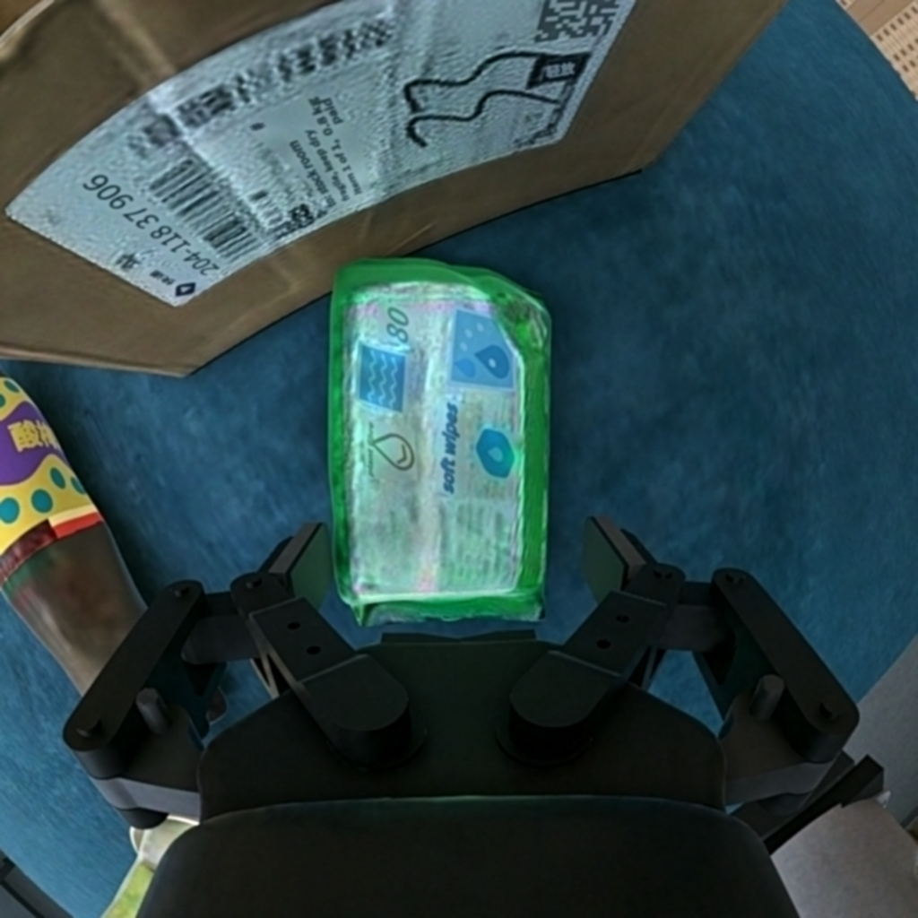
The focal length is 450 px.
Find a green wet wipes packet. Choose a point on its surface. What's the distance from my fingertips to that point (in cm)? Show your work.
Where the fingertips would meet: pixel (456, 539), depth: about 15.3 cm
Green wet wipes packet: pixel (407, 348), depth: about 13.9 cm
Forward = object depth - fingertip depth = 13.9 - 15.3 = -1.4 cm
Right of the fingertips: about -1.5 cm
Down from the fingertips: about -6.2 cm
Straight-line distance = sqrt(forward^2 + right^2 + down^2) = sqrt((-1.4)^2 + (-1.5)^2 + (-6.2)^2) = 6.5 cm
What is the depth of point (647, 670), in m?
0.083
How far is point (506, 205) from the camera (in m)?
0.163
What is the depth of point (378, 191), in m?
0.114
